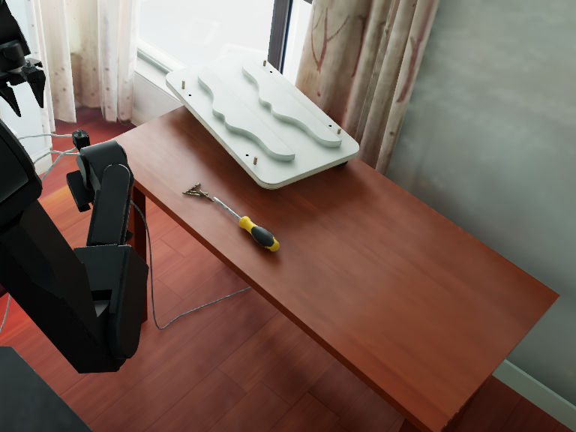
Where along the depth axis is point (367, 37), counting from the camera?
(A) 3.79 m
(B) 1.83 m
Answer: (B) 1.83 m
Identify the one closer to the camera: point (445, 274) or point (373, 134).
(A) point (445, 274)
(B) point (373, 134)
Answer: (A) point (445, 274)
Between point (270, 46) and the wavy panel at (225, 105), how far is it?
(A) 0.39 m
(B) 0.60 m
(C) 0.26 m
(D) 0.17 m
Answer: (B) 0.60 m
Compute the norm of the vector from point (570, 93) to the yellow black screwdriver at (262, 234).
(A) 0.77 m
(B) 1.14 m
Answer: (A) 0.77 m
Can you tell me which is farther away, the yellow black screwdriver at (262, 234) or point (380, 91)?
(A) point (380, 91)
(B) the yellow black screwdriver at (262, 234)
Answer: (A) point (380, 91)
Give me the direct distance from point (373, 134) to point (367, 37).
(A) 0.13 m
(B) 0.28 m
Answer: (B) 0.28 m
